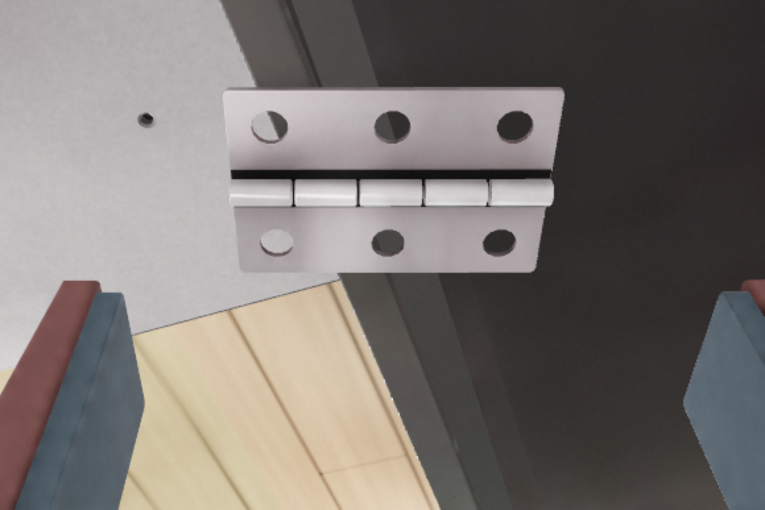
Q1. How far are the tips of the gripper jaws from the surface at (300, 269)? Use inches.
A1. Roughly 1.3 inches.

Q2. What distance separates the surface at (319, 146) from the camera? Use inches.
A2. Roughly 4.9 inches from the viewpoint.

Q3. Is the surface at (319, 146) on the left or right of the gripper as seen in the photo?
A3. My answer: left.

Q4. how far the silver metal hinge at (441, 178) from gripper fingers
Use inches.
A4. Approximately 1.0 inches.

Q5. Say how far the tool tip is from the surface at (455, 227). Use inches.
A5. roughly 1.0 inches

